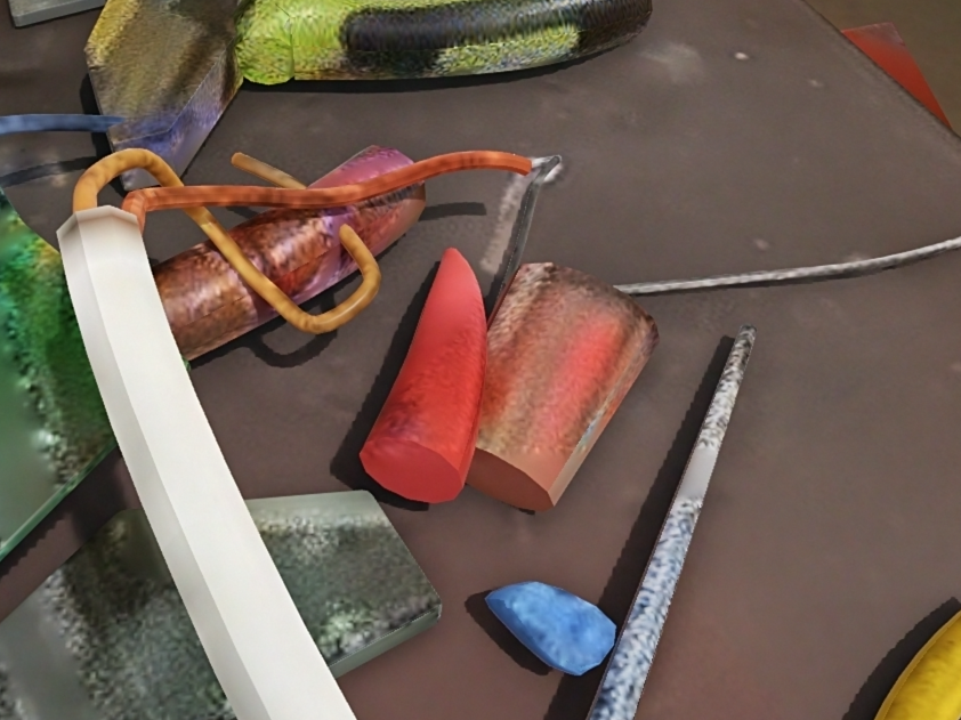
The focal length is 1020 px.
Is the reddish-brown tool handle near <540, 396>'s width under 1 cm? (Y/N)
N
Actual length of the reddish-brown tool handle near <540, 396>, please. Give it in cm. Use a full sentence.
From one end to the other, the reddish-brown tool handle near <540, 396> is roughly 3.8 cm.
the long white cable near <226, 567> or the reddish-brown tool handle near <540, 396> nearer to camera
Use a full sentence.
From the camera's viewpoint, the closer of the long white cable near <226, 567> and the reddish-brown tool handle near <540, 396> is the long white cable.
